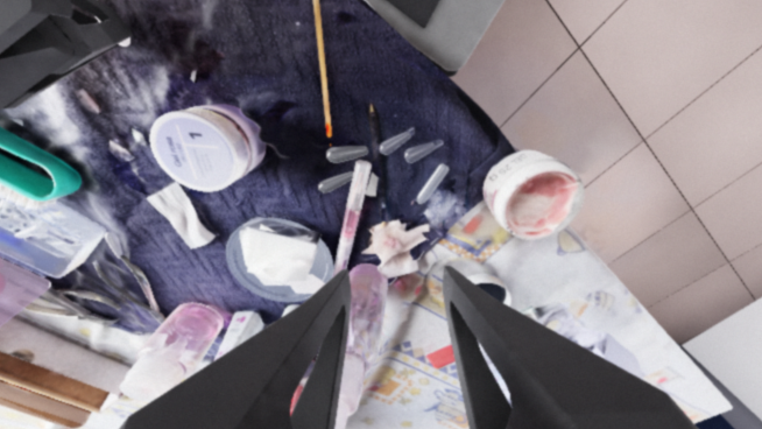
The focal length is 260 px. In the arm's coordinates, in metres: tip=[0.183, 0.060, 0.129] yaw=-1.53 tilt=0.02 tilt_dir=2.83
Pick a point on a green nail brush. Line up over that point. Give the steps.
Green nail brush: pixel (65, 178)
Where the gripper would land: (394, 180)
Offset right in the picture ≈ -0.253 m
Offset up in the picture ≈ 0.013 m
Picture right, in the arm's axes = (cos(yaw), sin(yaw)) = (cos(-1.53), sin(-1.53)) = (0.041, -0.999)
Picture up, in the arm's axes = (-sin(yaw), cos(yaw)) = (0.999, 0.041)
Move = offset right × picture right + offset up × picture up = -0.253 × (0.041, -0.999) + 0.013 × (0.999, 0.041) = (0.003, 0.253) m
Target = tip + move = (0.183, 0.060) + (0.003, 0.253) = (0.186, 0.313) m
Distance to move = √(0.003² + 0.253²) = 0.253 m
Lined up before moving (within 0.02 m)? 0.253 ≥ 0.02, so no
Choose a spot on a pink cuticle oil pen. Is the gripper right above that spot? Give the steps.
Pink cuticle oil pen: pixel (340, 265)
Where the gripper would land: (394, 180)
Offset right in the picture ≈ -0.053 m
Offset up in the picture ≈ -0.079 m
Picture right, in the arm's axes = (cos(yaw), sin(yaw)) = (cos(-1.53), sin(-1.53)) = (0.041, -0.999)
Picture up, in the arm's axes = (-sin(yaw), cos(yaw)) = (0.999, 0.041)
Move = offset right × picture right + offset up × picture up = -0.053 × (0.041, -0.999) + (-0.079) × (0.999, 0.041) = (-0.081, 0.050) m
Target = tip + move = (0.183, 0.060) + (-0.081, 0.050) = (0.102, 0.110) m
Distance to move = √((-0.081)² + 0.050²) = 0.095 m
Lined up (within 0.02 m)? 0.095 ≥ 0.02, so no
